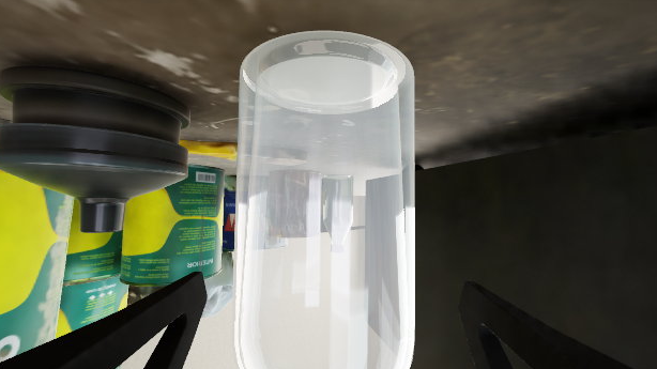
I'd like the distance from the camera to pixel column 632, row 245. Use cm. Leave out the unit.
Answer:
11.8
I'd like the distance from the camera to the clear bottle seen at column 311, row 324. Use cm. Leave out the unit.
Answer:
7.5
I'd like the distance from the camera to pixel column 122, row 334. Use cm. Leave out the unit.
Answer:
6.7
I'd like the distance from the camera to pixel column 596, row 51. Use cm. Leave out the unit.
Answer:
11.0
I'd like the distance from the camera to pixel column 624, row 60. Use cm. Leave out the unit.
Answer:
11.6
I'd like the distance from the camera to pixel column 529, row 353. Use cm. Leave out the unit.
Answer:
7.0
